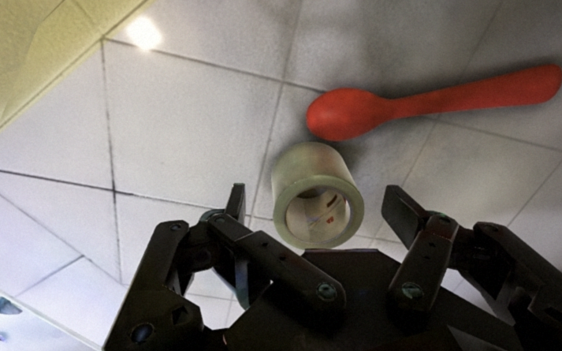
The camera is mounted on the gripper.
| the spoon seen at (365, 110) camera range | 16.0 centimetres |
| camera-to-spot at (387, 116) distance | 16.4 centimetres |
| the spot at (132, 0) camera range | 13.9 centimetres |
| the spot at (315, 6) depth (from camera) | 14.2 centimetres |
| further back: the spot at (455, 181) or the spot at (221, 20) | The spot at (455, 181) |
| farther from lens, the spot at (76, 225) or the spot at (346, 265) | The spot at (76, 225) |
